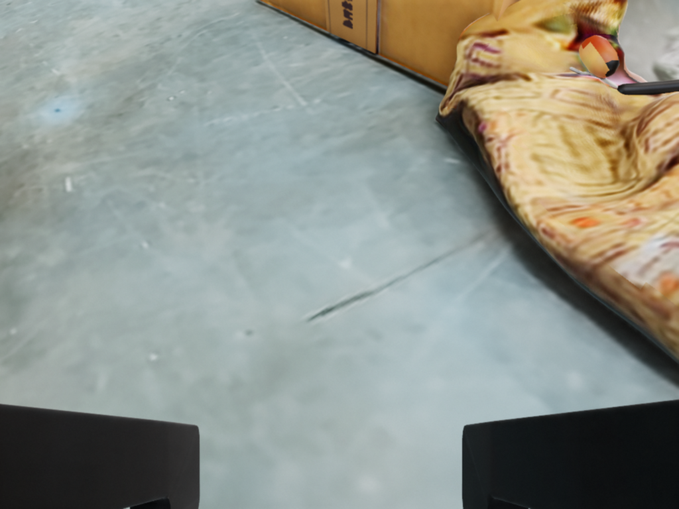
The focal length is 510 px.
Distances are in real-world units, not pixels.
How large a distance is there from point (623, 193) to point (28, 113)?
34.4 cm

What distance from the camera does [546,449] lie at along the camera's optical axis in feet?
0.175

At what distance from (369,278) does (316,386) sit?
5.3 centimetres

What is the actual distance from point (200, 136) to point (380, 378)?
18.1 centimetres

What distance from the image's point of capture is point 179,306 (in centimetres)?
21.9

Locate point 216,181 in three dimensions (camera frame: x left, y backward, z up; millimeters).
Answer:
(65, -268, 38)

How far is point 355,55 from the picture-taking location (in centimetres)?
33.4

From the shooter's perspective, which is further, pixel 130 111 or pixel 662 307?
pixel 130 111

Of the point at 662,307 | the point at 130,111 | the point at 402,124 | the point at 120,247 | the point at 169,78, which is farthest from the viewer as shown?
the point at 169,78

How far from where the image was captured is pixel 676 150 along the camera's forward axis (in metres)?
0.206

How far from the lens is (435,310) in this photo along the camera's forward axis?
207 millimetres

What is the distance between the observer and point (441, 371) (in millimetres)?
190

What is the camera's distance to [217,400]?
191 mm

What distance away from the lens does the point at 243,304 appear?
21.7 cm

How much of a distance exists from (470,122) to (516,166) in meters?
0.041

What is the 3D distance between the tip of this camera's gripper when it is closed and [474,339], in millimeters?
124

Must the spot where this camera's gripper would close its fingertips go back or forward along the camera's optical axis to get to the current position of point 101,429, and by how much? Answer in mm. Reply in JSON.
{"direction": "back", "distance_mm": 34}

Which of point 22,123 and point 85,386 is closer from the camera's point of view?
point 85,386

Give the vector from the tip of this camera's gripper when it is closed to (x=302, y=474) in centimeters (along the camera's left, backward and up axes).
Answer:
(1.1, -8.5, -3.8)

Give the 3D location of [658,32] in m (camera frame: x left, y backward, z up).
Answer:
(-0.202, -0.320, 0.141)

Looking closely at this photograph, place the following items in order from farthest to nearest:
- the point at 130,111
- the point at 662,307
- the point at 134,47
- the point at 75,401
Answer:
the point at 134,47 → the point at 130,111 → the point at 75,401 → the point at 662,307

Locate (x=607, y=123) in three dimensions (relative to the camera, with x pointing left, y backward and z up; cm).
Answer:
(-12.3, -23.3, 6.0)

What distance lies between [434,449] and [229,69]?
0.891 feet

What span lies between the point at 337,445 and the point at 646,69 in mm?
279

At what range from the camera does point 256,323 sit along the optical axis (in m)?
0.210

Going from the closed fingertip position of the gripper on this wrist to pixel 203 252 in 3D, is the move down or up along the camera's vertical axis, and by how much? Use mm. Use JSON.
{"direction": "up", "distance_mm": 37}

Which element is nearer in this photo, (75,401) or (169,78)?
(75,401)
